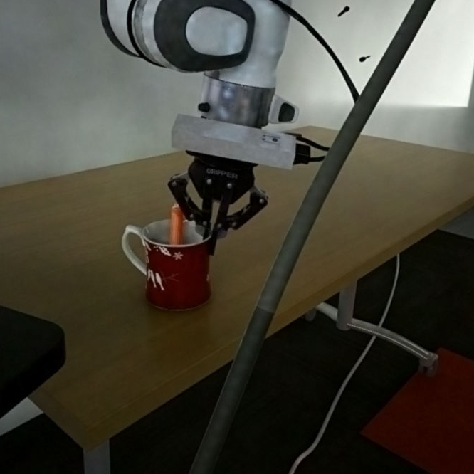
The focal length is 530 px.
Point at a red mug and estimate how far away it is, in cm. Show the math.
Position in the image: (164, 270)
Endpoints: (167, 219), (167, 309)
Size in the image = 309 - 219 = 90 px
True size ~ 12.6 cm
Depth = focal length * true size / size in the image = 530 * 12.6 / 90 = 74.2 cm
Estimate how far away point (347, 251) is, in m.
0.895
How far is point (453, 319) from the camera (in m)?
2.168
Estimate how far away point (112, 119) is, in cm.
135.5
